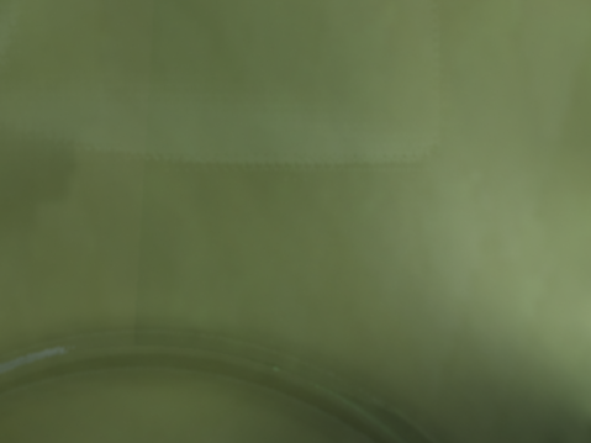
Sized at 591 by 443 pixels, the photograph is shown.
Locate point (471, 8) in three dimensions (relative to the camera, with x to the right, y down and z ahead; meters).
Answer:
(0.013, -0.016, 0.069)

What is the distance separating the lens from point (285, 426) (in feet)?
0.292

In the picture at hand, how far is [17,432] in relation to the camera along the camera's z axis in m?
0.082

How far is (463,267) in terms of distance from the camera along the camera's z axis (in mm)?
78

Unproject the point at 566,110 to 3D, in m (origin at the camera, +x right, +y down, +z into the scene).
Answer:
(0.019, -0.008, 0.067)

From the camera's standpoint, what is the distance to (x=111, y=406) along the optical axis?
87 millimetres

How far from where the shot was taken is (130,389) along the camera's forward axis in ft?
0.293

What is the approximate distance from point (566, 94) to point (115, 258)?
0.146 feet

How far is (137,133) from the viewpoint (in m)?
0.079

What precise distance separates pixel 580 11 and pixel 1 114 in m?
0.046

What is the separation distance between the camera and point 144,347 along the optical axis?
9.3 centimetres

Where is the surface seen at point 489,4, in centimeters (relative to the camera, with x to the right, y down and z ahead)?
(1.4, -1.6, 6.8)

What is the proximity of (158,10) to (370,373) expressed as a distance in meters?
0.042

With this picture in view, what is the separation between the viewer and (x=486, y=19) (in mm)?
68

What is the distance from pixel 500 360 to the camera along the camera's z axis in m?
0.078
